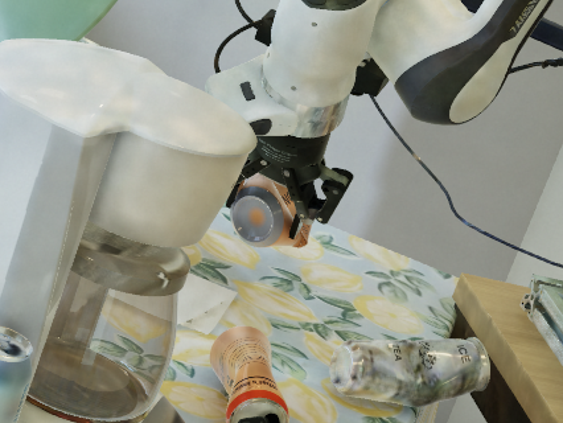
(1) Would you say the coffee maker at (11,250) or the silver can at (446,373) is farther from the camera?
Solution: The silver can, I'd say.
(2) What's the range from the camera to the orange can at (254,409)? Report lengths in metres.
Solution: The orange can at (254,409) sits about 2.34 m away.
(3) the depth at pixel (119,286)? Report lengths in metres.
Solution: I'd estimate 2.15 m.
(4) What depth does the camera see pixel (442,41) at? Report lengths in metres.
Solution: 2.40 m from the camera.
